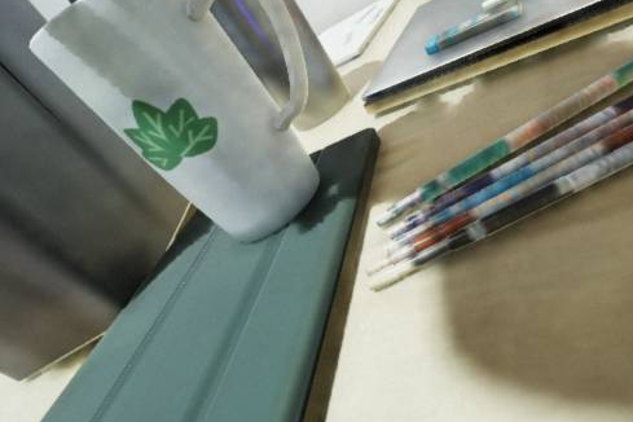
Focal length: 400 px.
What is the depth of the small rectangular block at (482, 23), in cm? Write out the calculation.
Real size ≈ 7.7 cm
Edge pixels: (424, 49), (521, 6)
Size in pixels = √((521 - 424)² + (49 - 6)²) = 106 px
Distance from the camera = focal length × real size / size in pixels = 400 × 7.7 / 106 = 29.1 cm
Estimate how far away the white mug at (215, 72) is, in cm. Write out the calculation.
Real size ≈ 11.2 cm
Edge pixels: (137, 153), (283, 3)
Size in pixels = √((283 - 137)² + (153 - 3)²) = 209 px
Distance from the camera = focal length × real size / size in pixels = 400 × 11.2 / 209 = 21.4 cm
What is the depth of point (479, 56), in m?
0.290
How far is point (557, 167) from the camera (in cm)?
17.1
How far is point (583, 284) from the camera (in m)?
0.134
